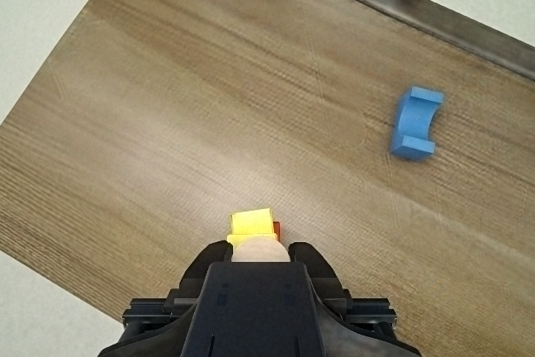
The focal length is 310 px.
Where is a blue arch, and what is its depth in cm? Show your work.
Location: (409, 127)
Opposite edges: (410, 158), (423, 89)
Apparent span = sqrt((423 - 410)^2 + (158 - 89)^2) = 70 px
Real span: about 6.6 cm
Depth = focal length * real span / apparent span = 310 * 6.6 / 70 = 29.2 cm
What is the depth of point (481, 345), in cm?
28.4
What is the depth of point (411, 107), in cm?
30.5
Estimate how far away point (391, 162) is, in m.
0.314
